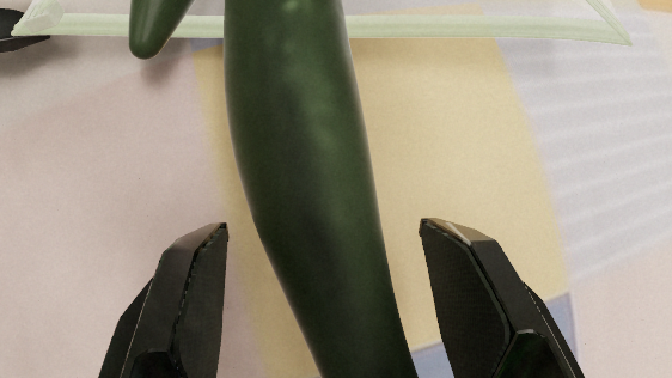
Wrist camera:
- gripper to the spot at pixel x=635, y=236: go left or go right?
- Right
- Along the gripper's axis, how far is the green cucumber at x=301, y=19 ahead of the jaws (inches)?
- Roughly 0.8 inches
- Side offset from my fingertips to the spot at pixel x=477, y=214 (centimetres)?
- 6.7 centimetres to the right
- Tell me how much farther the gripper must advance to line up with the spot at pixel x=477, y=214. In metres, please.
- Roughly 0.040 metres
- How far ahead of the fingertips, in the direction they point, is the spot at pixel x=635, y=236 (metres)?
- Roughly 0.033 metres
